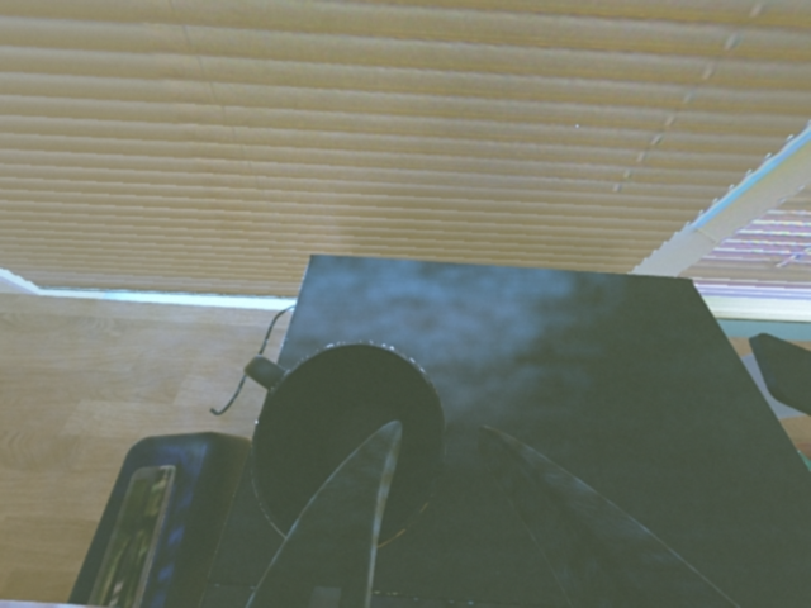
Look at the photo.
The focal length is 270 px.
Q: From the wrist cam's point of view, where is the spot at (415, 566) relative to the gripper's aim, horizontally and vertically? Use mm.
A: Left by 12 mm, down by 99 mm.
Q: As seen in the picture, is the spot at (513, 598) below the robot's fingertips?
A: Yes.
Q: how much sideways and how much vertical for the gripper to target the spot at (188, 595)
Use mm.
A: Left by 214 mm, down by 194 mm.
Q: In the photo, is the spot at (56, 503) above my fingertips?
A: No.
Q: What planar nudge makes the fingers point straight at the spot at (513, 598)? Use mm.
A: Right by 49 mm, down by 113 mm.
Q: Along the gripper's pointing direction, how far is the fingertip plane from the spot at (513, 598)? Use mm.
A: About 32 mm.
